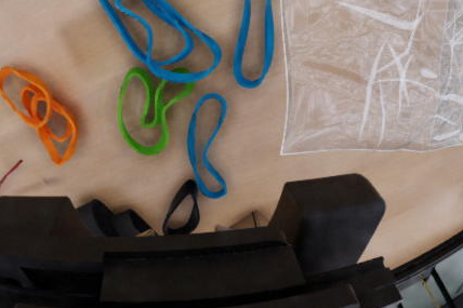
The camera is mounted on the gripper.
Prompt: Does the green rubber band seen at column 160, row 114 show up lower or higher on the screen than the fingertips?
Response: higher

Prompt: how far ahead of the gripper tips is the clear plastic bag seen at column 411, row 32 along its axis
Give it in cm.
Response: 1.0 cm

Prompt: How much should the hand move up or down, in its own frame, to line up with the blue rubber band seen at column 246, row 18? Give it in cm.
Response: up: 11.2 cm

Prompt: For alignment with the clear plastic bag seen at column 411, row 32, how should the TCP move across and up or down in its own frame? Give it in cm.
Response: right: 12.2 cm, up: 11.8 cm

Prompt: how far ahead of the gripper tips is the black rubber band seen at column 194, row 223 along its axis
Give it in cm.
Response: 3.5 cm

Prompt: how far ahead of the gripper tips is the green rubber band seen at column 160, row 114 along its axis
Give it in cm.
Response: 3.9 cm

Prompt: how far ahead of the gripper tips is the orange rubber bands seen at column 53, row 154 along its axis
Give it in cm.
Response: 3.1 cm

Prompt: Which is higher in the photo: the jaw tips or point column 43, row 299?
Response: the jaw tips

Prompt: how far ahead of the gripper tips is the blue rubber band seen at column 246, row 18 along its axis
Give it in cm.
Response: 3.7 cm

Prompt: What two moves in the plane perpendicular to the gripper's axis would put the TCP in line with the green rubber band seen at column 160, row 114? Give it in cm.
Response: left: 1.1 cm, up: 5.7 cm

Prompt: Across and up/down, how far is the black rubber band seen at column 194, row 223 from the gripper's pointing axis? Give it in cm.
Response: right: 0.8 cm, down: 3.1 cm

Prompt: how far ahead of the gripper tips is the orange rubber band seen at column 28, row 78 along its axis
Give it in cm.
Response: 4.1 cm

